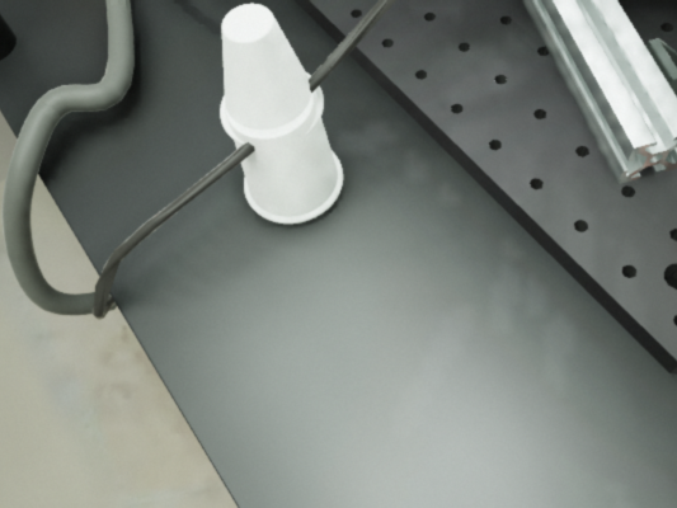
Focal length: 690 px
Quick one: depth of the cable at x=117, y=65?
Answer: Approx. 32.8 cm
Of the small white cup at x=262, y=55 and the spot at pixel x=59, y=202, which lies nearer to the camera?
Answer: The small white cup at x=262, y=55
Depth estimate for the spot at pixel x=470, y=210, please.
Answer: Approx. 29.5 cm
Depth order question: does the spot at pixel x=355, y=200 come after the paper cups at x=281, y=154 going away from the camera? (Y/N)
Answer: Y
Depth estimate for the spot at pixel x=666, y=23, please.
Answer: Approx. 31.4 cm
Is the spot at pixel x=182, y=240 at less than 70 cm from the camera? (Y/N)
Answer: Y
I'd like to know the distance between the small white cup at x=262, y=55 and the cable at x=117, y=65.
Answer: Approx. 12.9 cm
